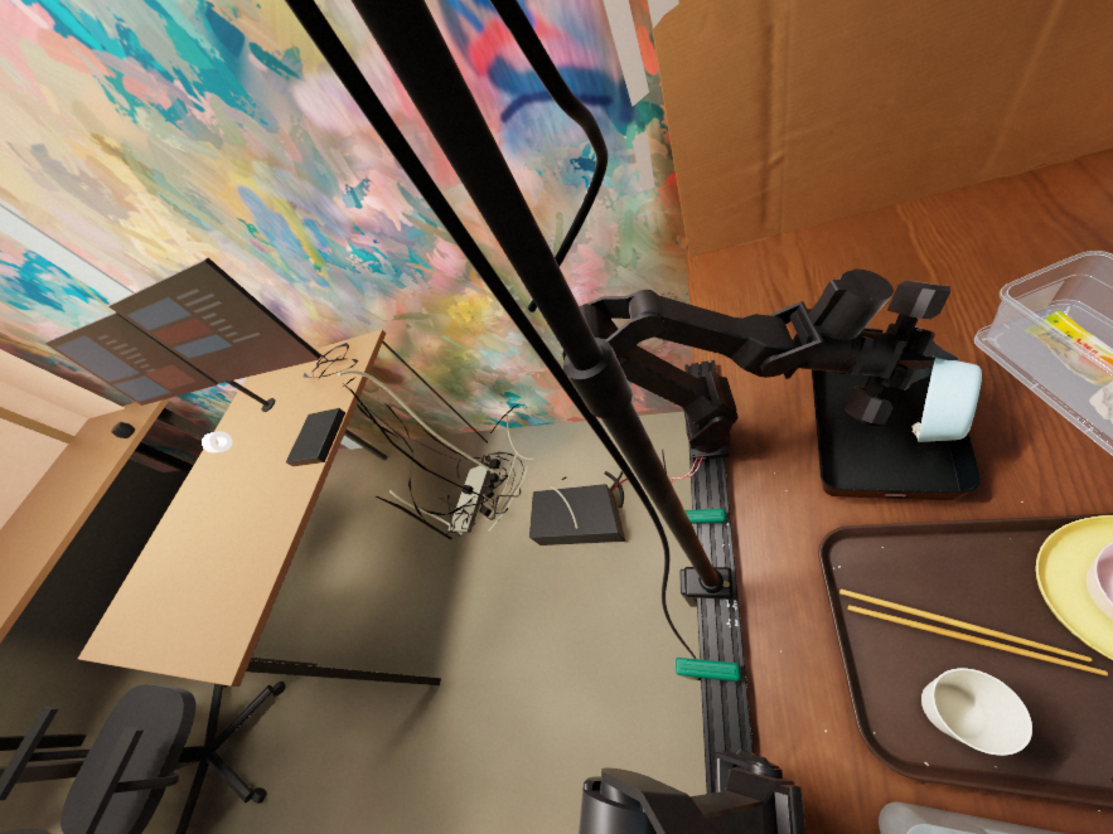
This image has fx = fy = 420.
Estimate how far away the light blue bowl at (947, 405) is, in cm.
53.9
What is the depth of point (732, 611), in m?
0.63
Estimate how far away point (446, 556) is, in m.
1.84
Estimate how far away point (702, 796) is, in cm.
35.6
